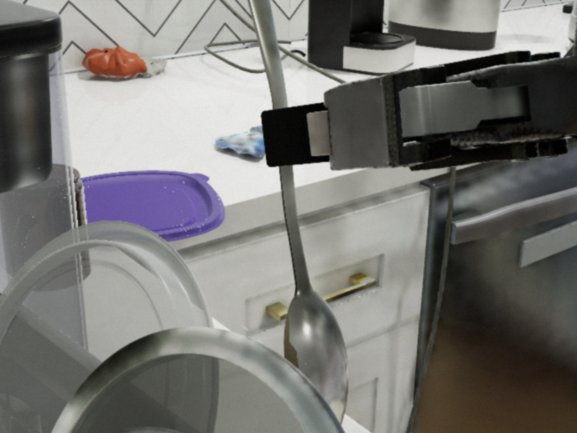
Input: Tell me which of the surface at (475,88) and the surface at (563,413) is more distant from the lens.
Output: surface at (563,413)
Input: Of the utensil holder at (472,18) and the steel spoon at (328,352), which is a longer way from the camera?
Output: utensil holder
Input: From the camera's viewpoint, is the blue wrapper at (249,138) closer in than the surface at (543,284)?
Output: Yes.
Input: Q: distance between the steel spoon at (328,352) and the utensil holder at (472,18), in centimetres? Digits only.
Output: 137.3
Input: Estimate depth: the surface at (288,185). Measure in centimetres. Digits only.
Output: 33.8
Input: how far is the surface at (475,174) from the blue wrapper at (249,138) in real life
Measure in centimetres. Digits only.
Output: 31.9
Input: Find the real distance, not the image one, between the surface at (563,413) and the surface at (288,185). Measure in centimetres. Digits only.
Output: 134.2
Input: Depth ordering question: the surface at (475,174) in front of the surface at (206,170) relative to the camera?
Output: No.
